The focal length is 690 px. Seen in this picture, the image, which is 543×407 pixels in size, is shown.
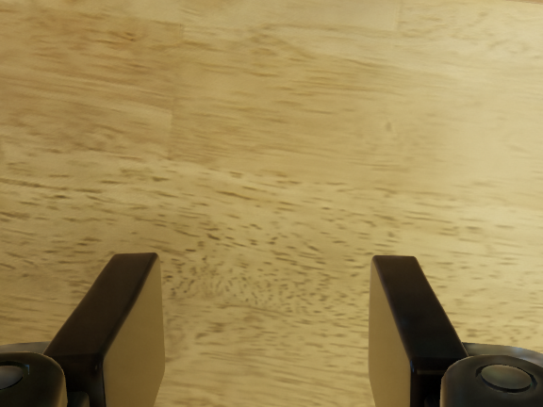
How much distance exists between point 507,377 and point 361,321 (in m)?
0.26

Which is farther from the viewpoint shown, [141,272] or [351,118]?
[351,118]

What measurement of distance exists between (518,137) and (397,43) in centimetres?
6.9

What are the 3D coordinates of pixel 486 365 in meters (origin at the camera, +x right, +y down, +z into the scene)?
(0.021, 0.016, 0.068)

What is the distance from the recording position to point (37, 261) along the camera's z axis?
339 mm

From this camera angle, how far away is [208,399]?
1.097 feet

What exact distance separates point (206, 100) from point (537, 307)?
0.592 ft

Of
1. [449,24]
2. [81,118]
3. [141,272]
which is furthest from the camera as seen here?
[81,118]

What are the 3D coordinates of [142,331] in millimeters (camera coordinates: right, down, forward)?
(-18, 18, 96)

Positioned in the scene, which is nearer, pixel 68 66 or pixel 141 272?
pixel 141 272

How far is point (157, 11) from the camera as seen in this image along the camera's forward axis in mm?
325

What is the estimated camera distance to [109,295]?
0.302ft

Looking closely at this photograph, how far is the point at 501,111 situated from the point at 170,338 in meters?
0.19

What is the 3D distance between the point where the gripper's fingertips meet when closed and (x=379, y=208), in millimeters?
214

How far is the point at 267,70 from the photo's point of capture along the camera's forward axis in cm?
32.1

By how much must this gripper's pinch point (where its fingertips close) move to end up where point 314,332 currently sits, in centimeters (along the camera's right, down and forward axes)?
(2.1, 4.4, 21.4)

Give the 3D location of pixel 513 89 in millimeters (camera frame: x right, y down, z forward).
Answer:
(109, -52, 310)

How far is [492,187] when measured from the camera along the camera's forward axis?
0.31m

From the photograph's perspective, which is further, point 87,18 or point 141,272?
point 87,18

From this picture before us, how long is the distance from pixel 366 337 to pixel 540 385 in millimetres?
265

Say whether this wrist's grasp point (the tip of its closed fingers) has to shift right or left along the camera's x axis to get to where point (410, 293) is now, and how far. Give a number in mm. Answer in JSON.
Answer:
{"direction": "right", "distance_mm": 19}

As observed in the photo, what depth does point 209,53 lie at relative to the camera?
12.75 inches

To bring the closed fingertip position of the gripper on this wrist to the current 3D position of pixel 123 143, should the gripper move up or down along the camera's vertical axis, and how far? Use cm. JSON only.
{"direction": "up", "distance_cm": 4.6}

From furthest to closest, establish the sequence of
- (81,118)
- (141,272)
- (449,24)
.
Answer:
(81,118) → (449,24) → (141,272)

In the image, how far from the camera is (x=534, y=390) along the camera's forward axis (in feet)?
0.21

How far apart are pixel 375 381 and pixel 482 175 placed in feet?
0.75

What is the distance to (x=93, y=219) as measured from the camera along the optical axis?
1.098 ft
